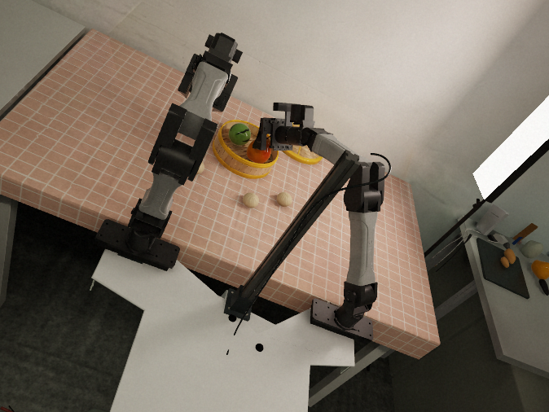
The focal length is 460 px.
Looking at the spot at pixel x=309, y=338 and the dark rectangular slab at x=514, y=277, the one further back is the dark rectangular slab at x=514, y=277.
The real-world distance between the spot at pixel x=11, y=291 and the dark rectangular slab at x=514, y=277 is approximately 2.00 meters.
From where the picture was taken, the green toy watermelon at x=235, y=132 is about 1.53 meters away.
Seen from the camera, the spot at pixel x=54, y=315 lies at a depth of 1.72 meters.
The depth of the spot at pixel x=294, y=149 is 1.74 meters.
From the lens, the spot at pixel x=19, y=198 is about 1.17 meters away.
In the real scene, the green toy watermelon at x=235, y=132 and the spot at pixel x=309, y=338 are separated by 0.71 meters, point to point.
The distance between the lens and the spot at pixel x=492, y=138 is 1.84 meters.
